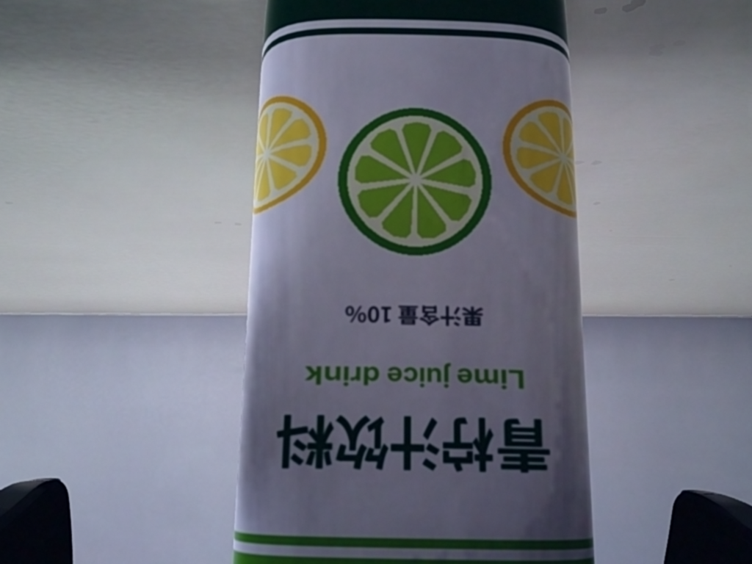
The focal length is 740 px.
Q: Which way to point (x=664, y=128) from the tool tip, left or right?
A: right
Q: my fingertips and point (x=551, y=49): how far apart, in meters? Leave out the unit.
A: 0.086
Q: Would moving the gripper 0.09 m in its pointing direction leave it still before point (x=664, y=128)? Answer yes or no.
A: yes
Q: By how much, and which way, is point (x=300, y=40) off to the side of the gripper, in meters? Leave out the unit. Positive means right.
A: -0.011
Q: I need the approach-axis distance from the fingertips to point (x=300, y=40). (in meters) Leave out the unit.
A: 0.031
